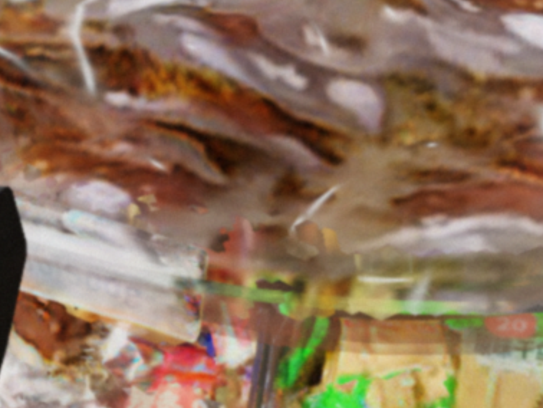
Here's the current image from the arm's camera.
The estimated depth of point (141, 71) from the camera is 17.0cm.
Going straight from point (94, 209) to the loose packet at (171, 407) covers 20.0cm.
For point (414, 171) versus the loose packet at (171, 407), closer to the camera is point (414, 171).
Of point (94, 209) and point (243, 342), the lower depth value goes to point (94, 209).
